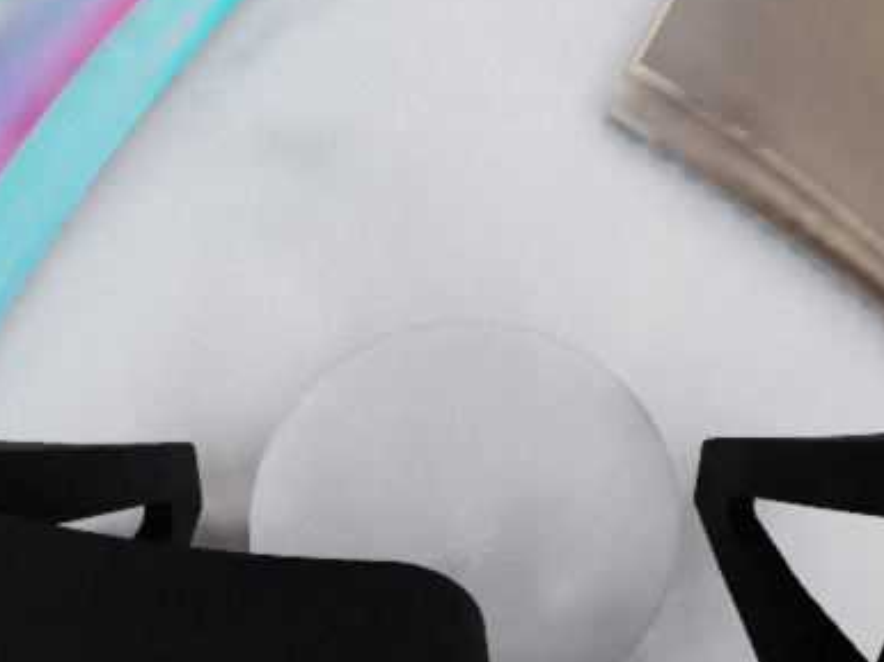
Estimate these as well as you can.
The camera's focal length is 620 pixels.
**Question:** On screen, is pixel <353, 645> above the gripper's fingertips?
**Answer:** no

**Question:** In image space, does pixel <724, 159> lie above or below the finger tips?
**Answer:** above

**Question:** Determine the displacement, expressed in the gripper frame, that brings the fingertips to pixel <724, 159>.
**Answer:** right: 6.4 cm, up: 6.2 cm, forward: 2.7 cm

